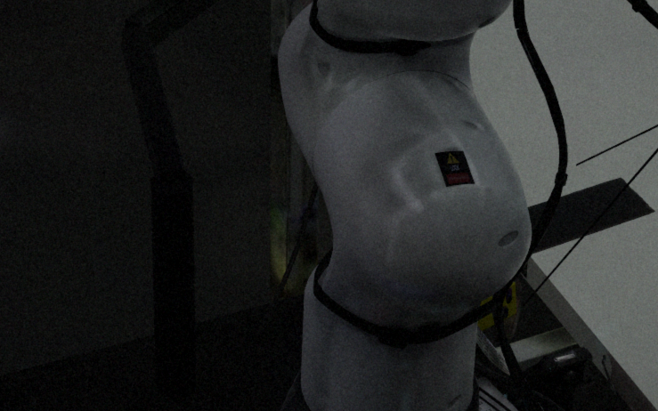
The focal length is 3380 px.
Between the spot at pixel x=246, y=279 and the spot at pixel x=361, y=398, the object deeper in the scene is the spot at pixel x=246, y=279.
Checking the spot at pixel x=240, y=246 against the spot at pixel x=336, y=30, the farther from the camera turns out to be the spot at pixel x=240, y=246.
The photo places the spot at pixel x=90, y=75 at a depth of 13.1 ft.
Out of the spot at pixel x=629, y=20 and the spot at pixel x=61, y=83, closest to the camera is the spot at pixel x=629, y=20.
